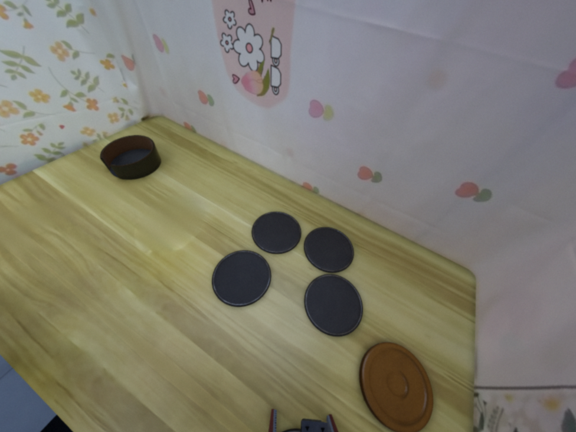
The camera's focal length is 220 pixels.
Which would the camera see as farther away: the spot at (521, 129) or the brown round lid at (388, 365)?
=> The brown round lid at (388, 365).
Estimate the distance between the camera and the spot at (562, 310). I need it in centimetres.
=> 28.0 cm.
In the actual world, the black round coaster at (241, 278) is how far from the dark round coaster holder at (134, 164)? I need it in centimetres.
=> 37.6 cm.
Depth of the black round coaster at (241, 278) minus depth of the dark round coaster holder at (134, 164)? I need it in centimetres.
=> -10.2 cm.
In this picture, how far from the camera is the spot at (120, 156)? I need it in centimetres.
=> 58.8 cm.
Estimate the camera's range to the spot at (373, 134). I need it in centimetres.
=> 38.4 cm.
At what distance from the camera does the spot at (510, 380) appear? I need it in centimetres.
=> 29.4 cm.
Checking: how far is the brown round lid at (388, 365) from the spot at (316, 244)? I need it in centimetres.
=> 24.2 cm.
